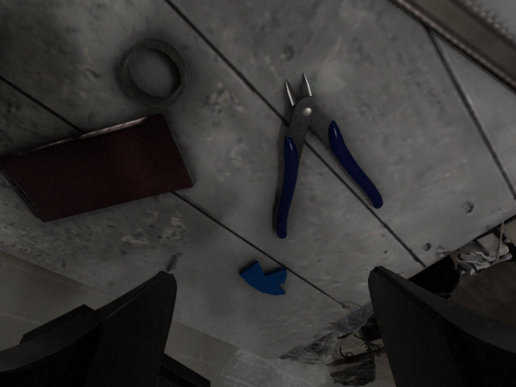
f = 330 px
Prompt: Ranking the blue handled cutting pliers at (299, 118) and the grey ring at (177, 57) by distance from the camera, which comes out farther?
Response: I think the blue handled cutting pliers.

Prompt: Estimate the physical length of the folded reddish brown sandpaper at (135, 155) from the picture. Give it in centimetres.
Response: Estimated 10.7 centimetres.

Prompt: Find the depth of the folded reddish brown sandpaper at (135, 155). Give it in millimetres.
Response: Maybe 206 millimetres.

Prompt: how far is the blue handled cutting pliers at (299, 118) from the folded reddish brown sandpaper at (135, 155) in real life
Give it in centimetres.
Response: 10.5 centimetres or so.

